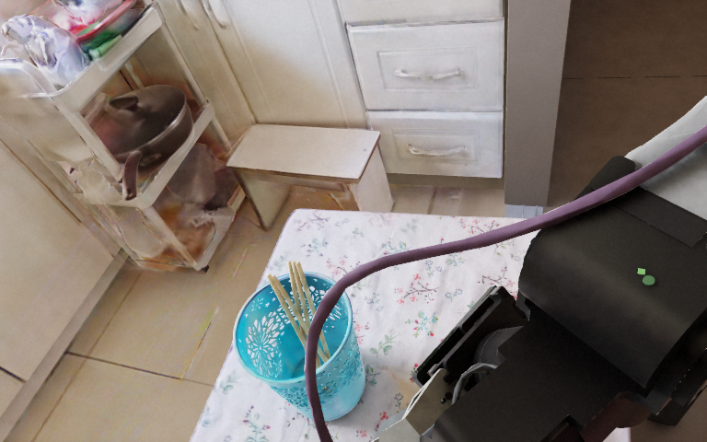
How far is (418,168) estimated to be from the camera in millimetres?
1289

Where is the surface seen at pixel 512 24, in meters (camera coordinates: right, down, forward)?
(0.298, -0.369, 0.920)

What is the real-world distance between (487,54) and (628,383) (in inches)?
34.50

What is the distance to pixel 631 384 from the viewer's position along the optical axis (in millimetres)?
224

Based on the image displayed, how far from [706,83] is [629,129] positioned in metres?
0.297

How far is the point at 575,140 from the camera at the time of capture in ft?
4.560

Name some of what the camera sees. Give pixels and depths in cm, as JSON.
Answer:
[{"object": "chopstick", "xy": [297, 330], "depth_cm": 57.0}, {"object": "small stool", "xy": [297, 147], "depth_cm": 121.5}, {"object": "side drawer", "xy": [434, 79], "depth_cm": 106.4}, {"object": "teal perforated utensil cup", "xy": [285, 381], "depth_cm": 47.5}]

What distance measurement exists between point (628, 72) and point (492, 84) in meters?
0.772

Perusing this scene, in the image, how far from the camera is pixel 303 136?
1240 mm

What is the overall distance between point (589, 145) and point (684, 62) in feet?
1.561

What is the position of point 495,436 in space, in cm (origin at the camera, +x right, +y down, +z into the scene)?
(6.2, 9.5, 21.5)

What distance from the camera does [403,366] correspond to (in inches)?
24.51

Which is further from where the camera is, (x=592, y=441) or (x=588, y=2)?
(x=588, y=2)

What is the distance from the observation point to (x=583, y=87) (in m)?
1.528

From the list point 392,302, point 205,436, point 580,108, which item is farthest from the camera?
point 580,108

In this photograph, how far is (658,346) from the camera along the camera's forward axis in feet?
0.615

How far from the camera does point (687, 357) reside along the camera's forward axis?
0.190m

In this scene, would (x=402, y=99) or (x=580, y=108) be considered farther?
(x=580, y=108)
